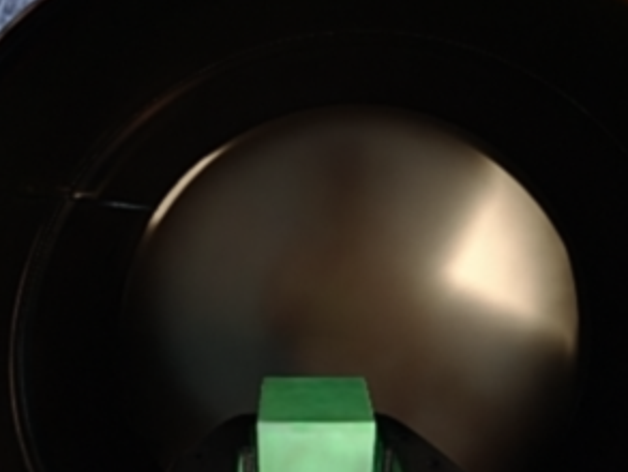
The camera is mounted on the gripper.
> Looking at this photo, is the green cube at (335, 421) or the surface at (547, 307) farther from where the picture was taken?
the surface at (547, 307)
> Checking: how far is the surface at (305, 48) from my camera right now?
110 millimetres
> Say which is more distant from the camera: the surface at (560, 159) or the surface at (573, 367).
the surface at (573, 367)
